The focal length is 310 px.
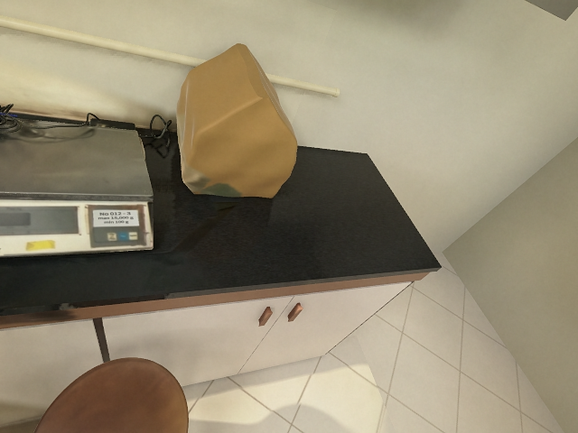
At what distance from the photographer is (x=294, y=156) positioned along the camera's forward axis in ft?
2.636

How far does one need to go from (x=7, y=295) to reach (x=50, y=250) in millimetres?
98

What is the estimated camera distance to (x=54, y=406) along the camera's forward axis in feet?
2.071

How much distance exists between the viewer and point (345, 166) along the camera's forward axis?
122.1 centimetres

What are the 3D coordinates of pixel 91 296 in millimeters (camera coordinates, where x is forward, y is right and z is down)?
(601, -382, 155)

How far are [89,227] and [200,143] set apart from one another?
11.29 inches

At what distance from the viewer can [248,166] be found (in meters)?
0.797

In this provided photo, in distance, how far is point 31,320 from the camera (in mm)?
612

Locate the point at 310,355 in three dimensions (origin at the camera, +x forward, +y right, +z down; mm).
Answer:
(1514, 104, 681)

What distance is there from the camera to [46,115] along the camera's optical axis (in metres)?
0.863

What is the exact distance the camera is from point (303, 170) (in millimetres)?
1108

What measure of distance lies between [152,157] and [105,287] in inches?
16.59

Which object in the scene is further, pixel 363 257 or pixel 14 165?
pixel 363 257

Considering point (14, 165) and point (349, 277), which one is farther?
point (349, 277)

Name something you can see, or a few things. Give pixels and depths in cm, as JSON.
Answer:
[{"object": "large scale", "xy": [37, 233], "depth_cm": 60.0}, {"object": "coiled power cord", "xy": [2, 118], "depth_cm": 65.0}, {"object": "cream cabinet door", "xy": [195, 356], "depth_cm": 104.7}, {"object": "brown paper sack", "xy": [218, 127], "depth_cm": 67.4}]

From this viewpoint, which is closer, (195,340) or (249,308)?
(249,308)

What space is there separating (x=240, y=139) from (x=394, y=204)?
687 mm

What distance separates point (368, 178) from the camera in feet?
4.004
